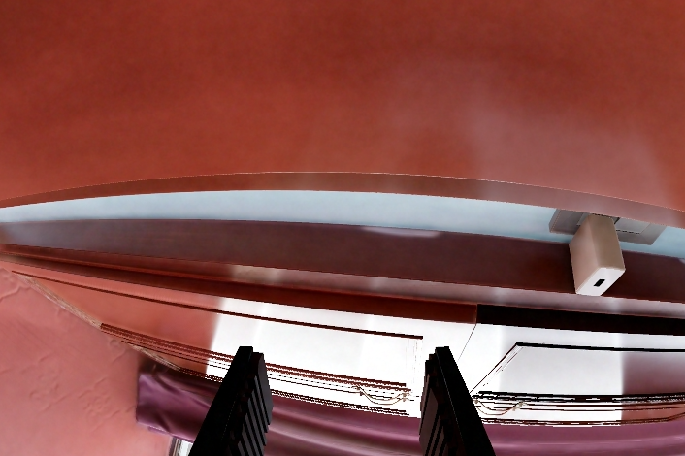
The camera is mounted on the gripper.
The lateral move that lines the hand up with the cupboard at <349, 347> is 0.1 centimetres right.
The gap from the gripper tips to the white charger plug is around 23.7 centimetres.
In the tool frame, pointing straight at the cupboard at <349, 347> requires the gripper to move down.
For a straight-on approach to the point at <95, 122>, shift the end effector 16.1 centimetres left and 8.4 centimetres up.
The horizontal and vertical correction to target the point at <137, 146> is 13.4 centimetres left and 6.3 centimetres up.
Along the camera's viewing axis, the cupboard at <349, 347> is 49.4 centimetres out.
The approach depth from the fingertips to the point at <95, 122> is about 11.9 centimetres.
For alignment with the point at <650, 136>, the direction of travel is right.
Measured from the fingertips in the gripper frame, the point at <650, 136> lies 14.2 centimetres right, 8.0 centimetres up and 5.4 centimetres forward.
